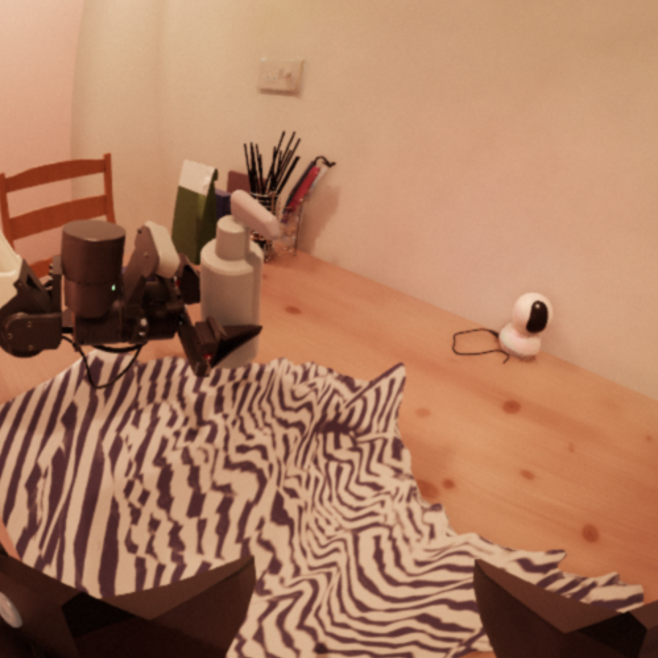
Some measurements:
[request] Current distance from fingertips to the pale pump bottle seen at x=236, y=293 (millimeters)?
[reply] Around 310 millimetres
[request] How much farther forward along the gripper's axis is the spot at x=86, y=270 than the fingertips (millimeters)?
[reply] Around 138 millimetres
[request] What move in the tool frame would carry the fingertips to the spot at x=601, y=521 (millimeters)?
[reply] Right: 282 millimetres / down: 146 millimetres / forward: 300 millimetres
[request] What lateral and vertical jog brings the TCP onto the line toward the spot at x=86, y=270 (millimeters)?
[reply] Left: 237 millimetres / up: 135 millimetres
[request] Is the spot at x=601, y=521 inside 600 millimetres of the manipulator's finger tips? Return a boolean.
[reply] True
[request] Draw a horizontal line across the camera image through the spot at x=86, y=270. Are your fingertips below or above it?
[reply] Below
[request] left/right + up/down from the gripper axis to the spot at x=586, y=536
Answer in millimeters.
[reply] Right: 249 millimetres / down: 151 millimetres
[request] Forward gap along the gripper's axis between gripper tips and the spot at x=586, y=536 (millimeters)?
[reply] Around 281 millimetres
